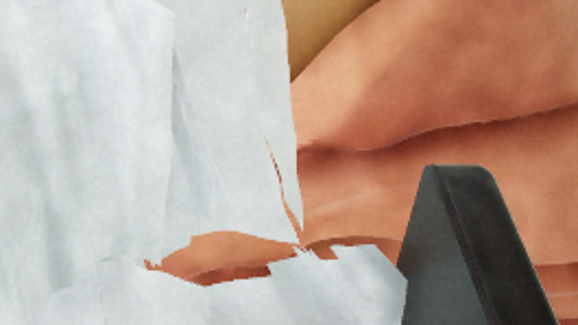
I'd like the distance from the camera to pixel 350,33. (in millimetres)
about 324mm
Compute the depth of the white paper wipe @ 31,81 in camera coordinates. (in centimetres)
about 7.8cm
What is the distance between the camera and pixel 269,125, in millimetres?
about 202mm
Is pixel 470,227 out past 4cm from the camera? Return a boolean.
true
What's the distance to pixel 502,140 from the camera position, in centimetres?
about 34.0cm
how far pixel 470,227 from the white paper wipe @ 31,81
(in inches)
about 1.8in
